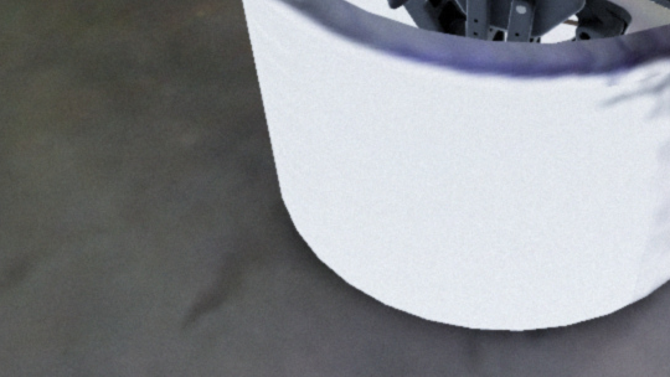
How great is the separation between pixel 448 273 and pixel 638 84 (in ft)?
0.544

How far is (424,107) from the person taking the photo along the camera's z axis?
1.033 m

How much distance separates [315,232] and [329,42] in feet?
0.612

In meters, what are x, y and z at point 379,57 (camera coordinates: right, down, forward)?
(0.020, -0.059, 1.007)

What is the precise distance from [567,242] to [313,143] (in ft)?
0.448

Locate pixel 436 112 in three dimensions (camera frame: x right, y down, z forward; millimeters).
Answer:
(47, -35, 1034)

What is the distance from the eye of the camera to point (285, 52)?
1078mm

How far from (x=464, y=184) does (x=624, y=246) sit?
10.5 centimetres

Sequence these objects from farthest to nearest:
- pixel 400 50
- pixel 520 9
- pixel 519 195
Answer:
pixel 520 9 → pixel 519 195 → pixel 400 50

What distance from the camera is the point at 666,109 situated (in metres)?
1.045

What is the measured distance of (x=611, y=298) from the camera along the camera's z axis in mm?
1159

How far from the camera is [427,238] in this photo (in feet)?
3.653

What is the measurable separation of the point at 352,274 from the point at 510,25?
0.156m

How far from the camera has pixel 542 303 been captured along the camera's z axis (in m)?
1.146

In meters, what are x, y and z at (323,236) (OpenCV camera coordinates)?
(-0.006, 0.025, 1.177)

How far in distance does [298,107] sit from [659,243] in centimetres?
20.1

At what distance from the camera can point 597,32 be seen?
114.1 centimetres

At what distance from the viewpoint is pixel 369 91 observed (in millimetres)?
1043

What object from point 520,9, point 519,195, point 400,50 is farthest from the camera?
point 520,9

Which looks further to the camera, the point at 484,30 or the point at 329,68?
the point at 484,30

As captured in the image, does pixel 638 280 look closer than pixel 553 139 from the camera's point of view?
No

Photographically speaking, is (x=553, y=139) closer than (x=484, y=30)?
Yes

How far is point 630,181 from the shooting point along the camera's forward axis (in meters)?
1.080
